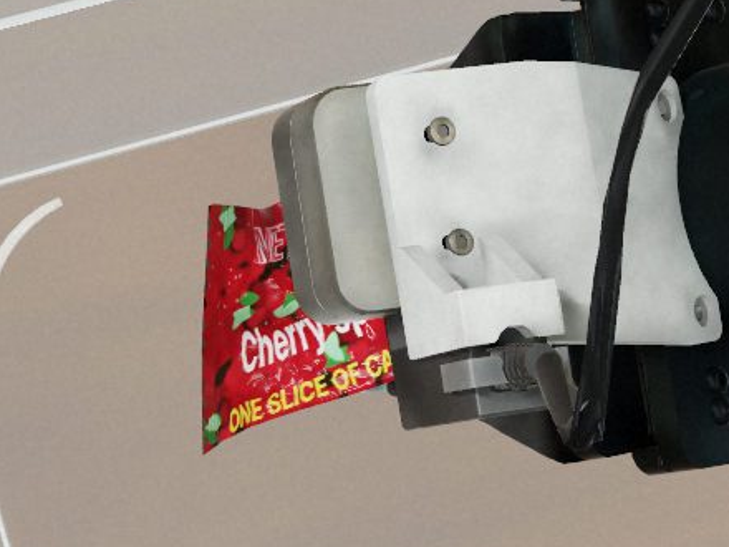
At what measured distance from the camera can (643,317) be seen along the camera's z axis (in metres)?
0.51

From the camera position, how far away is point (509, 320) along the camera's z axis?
465mm

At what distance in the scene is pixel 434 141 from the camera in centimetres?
48.9

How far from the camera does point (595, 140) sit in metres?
0.50

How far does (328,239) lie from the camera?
1.599ft

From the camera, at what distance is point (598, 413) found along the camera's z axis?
42.5cm

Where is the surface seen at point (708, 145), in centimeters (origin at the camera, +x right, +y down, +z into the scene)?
(6.6, -2.5, 51.5)

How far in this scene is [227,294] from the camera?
1.909 feet

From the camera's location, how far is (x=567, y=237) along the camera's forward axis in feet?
1.63

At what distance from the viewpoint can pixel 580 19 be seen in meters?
0.55

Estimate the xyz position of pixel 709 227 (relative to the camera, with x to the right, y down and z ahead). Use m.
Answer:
(0.066, -0.009, 0.514)
